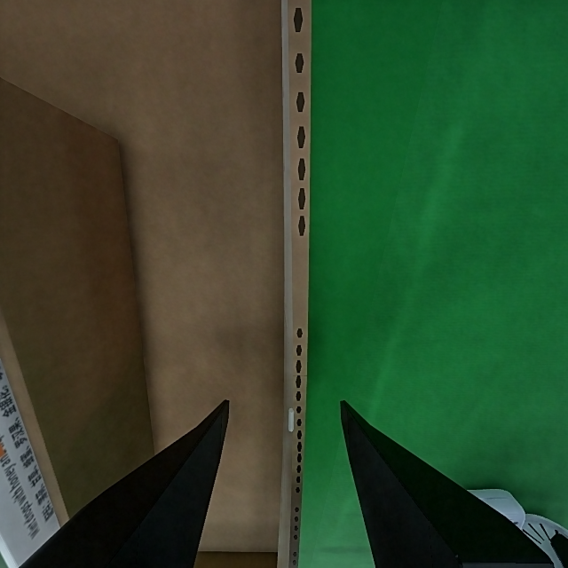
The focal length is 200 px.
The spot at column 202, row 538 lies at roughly 18.9 cm from the camera.
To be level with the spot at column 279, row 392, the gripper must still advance 2.3 cm.
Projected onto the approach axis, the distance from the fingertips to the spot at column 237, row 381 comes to 1.9 cm.
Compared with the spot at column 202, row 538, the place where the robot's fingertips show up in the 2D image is higher.
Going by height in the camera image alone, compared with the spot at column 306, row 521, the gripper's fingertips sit higher.
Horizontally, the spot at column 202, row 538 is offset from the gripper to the left.
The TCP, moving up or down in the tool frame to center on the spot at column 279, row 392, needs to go 0.9 cm up.
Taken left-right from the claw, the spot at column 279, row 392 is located 0.4 cm left.
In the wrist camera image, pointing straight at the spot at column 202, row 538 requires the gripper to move down.
